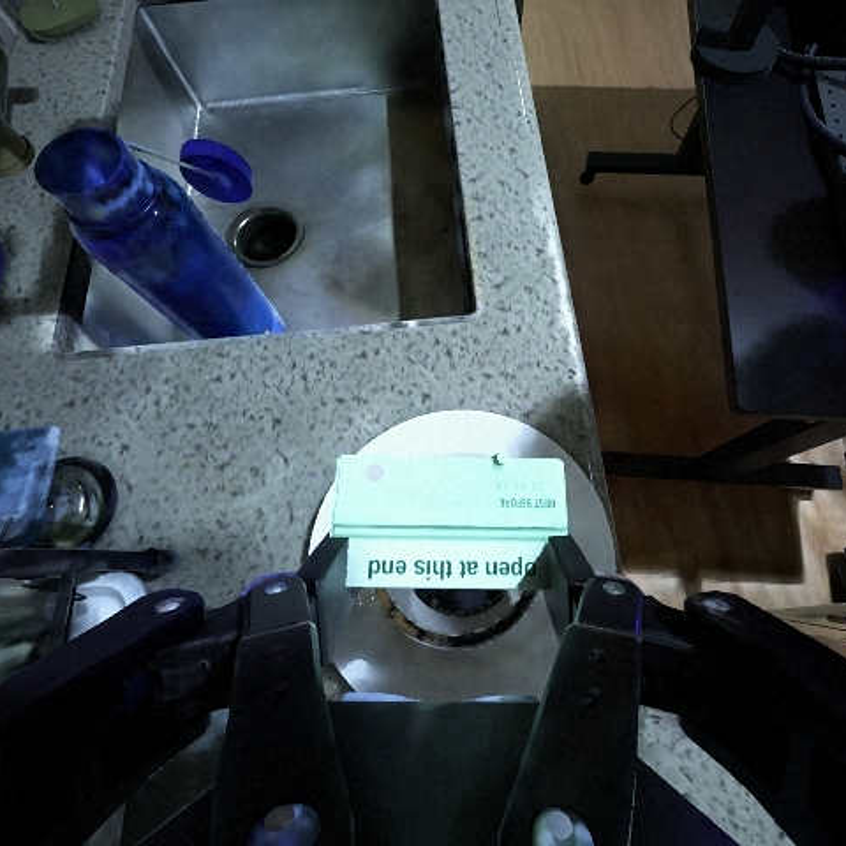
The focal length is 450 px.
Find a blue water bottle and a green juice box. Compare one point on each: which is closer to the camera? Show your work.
Blue water bottle: at (147, 238), depth ≈ 35.3 cm
Green juice box: at (462, 536), depth ≈ 12.6 cm
Depths: 12.6 < 35.3
Closer to the camera: green juice box
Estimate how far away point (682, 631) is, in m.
0.089
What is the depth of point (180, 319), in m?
0.443
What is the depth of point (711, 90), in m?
0.605
